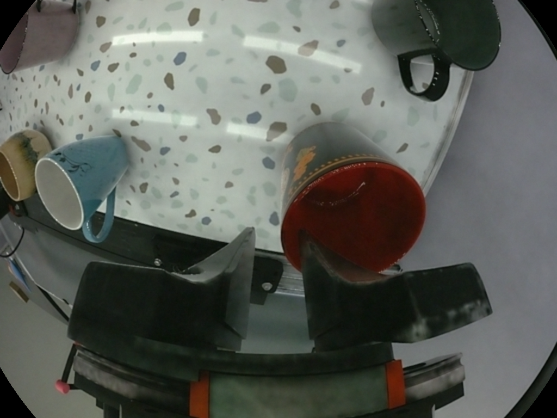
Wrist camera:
Q: Estimate the camera's range to the blue cup seen at (100,162).
(A) 164 millimeters
(B) 298 millimeters
A: A
Q: which one is more distant the dark green cup seen at (447,45) or the spot at pixel (419,85)
(A) the spot at pixel (419,85)
(B) the dark green cup seen at (447,45)
A: A
Q: Depth estimate for the spot at pixel (151,41), please.
(A) 252 millimeters
(B) 152 millimeters
(C) 419 millimeters
(D) 92 millimeters
A: B
Q: Tell me the distance from the camera to the spot at pixel (234,59).
(A) 171 millimeters
(B) 591 millimeters
(C) 318 millimeters
A: A
Q: What's the as-the-crow-flies distance from the dark green cup seen at (447,45) to the blue cup seen at (100,162)?
(A) 359 millimeters
(B) 191 millimeters
A: A
Q: how far behind the spot at pixel (182,355), depth-wise, is the spot at pixel (385,67)?
(A) 144 millimeters
(B) 290 millimeters
A: A
Q: Can you tell how far the spot at pixel (86,140) is from the camera?
(A) 160 millimeters
(B) 105 millimeters
(C) 368 millimeters
(D) 243 millimeters
A: A
Q: the depth at the spot at pixel (369,51)?
(A) 161 millimeters
(B) 227 millimeters
A: A
